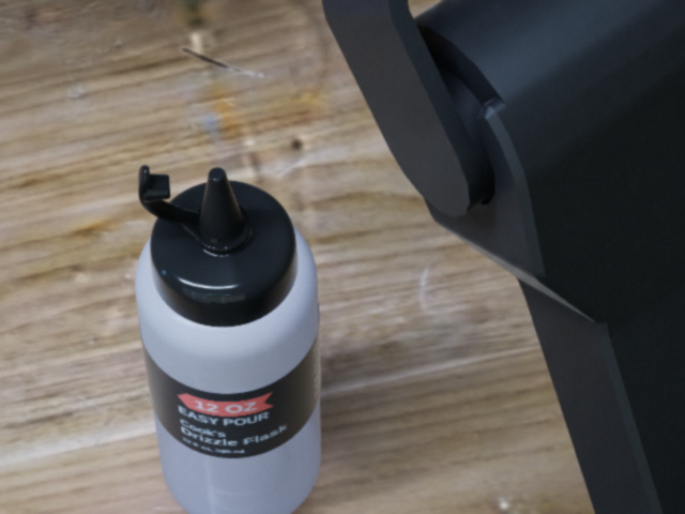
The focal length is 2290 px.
Prompt: Who's farther from the camera here, point 25,236 or the bottle at pixel 246,443?
A. point 25,236
B. the bottle at pixel 246,443
Response: A

Prompt: How far does point 489,440 lie from the point of view of this shot?
A. 333.0 centimeters
B. 171.7 centimeters
C. 45.7 centimeters
D. 88.6 centimeters
Response: D

Prompt: how far the bottle at pixel 246,443 from point 17,71
A. 80.7 centimeters
B. 143.9 centimeters
C. 45.2 centimeters
D. 25.3 centimeters
Response: D

Prompt: In three-dimensional space, how far apart are point 535,425 and point 489,440?
Response: 1.9 centimeters

Prompt: How far away does point 471,290 sit from the point where this was shot?
A. 187.5 centimeters
B. 92.1 centimeters
Response: B

